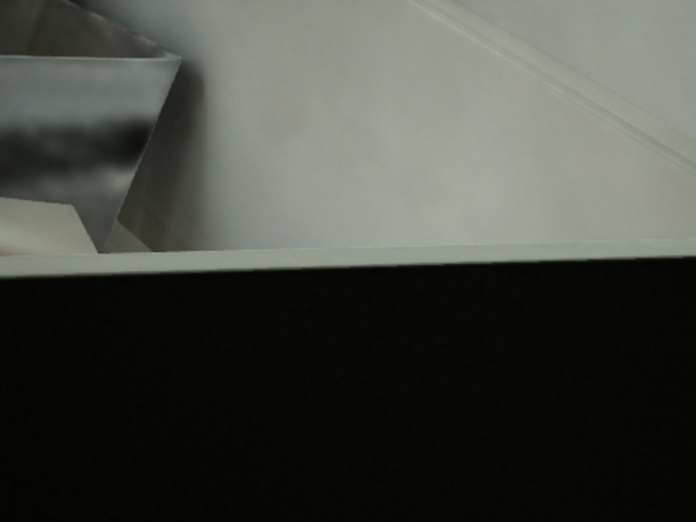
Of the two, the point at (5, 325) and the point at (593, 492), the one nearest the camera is the point at (5, 325).
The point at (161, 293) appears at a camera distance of 593 millimeters.
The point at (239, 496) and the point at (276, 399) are 26 millimeters apart.
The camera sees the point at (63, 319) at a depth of 582 millimeters.
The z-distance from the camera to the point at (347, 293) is 620 millimeters.
